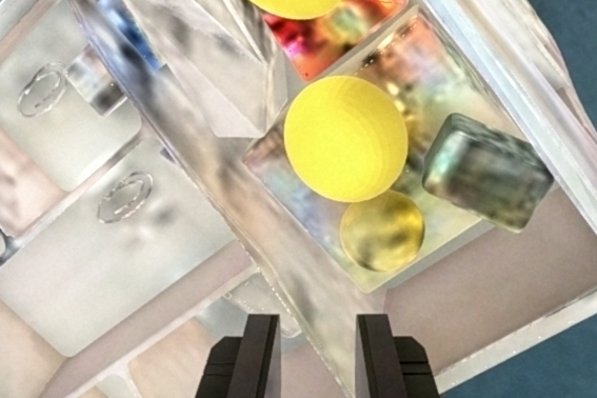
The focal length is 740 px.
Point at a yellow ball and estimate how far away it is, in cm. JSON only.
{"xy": [347, 116], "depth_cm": 17.9}
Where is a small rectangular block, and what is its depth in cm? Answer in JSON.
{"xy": [466, 151], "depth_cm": 18.6}
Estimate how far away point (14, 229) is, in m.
0.226
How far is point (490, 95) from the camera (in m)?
0.211
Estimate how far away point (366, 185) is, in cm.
18.4
